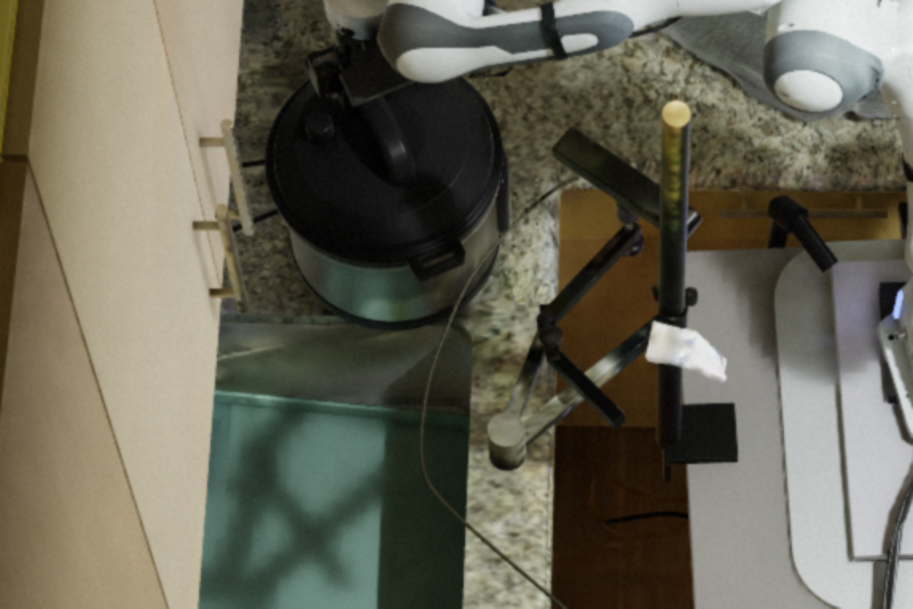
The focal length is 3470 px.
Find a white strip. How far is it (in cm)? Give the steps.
Position in the image: (666, 341)
Endpoints: (650, 339), (726, 362)
Apparent size = sqrt((726 - 650)^2 + (362 - 339)^2) = 79 px
Real size ≈ 8.6 cm
Depth = focal length * real size / apparent size = 3470 * 8.6 / 79 = 377.7 cm
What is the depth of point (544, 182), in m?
4.173
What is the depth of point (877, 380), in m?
4.005
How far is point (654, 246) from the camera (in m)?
4.376
